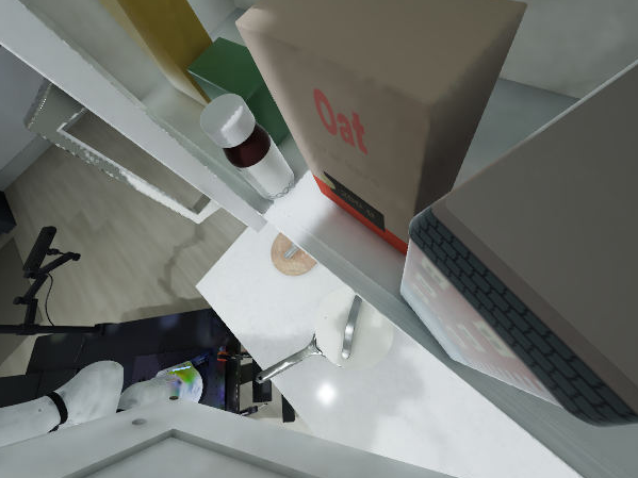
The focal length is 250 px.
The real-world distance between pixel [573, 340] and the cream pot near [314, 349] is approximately 65.7 centimeters.
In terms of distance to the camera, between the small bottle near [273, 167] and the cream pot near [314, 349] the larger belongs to the cream pot.
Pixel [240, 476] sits 16.3 centimeters from the camera.
